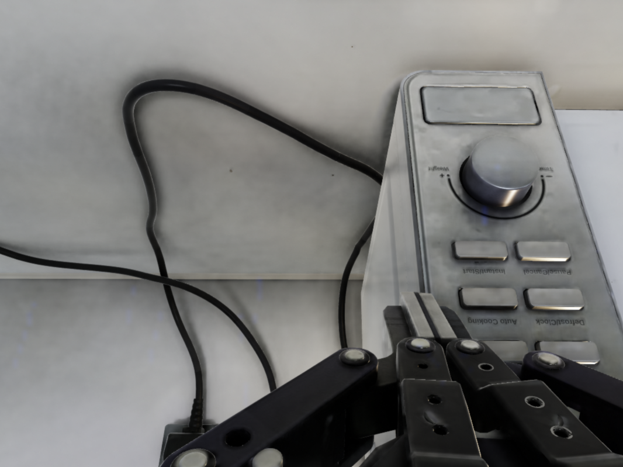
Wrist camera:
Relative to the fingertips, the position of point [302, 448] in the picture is lower.
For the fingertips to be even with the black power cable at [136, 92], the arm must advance 12.7 cm.
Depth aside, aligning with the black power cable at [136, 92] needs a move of 14.3 cm to the left and 8.4 cm up.
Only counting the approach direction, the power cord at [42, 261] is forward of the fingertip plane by 29.6 cm.
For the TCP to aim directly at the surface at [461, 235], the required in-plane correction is 2.9 cm to the right and 2.1 cm up.
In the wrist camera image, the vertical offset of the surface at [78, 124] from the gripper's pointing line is 6.4 cm up.
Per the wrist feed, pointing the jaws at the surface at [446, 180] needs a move up.
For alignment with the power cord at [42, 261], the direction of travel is left.
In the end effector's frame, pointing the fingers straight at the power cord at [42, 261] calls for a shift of 32.7 cm to the left and 7.8 cm down.
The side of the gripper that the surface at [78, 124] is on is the left.
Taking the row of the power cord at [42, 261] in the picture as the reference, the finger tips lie below it.
